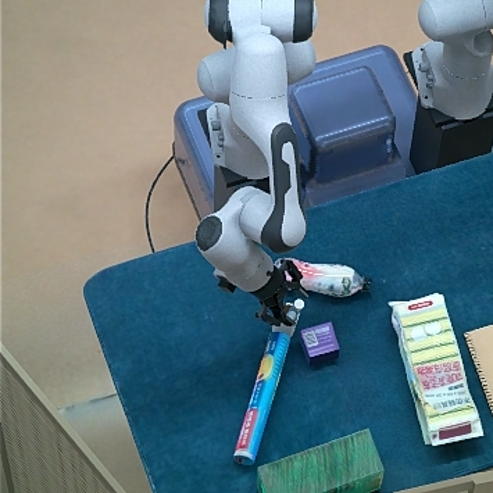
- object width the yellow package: 12 centimetres
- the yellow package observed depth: 448 centimetres
